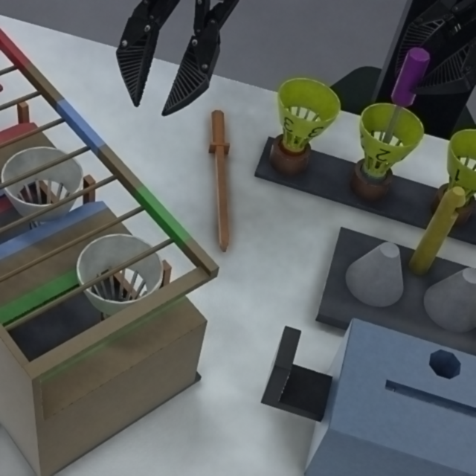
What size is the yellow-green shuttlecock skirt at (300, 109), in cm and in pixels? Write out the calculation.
Real size ≈ 6.4 cm
Edge pixels: (280, 86), (321, 133)
Apparent size = √((321 - 280)² + (133 - 86)²) = 62 px
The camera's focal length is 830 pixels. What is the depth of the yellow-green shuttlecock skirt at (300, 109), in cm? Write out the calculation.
Depth = focal length · real size / apparent size = 830 · 6.4 / 62 = 85.7 cm
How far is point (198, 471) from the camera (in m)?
0.690
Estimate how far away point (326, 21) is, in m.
2.390
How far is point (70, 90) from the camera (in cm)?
94.8
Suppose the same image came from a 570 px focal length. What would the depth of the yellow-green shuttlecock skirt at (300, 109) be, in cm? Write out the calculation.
Depth = focal length · real size / apparent size = 570 · 6.4 / 62 = 58.8 cm
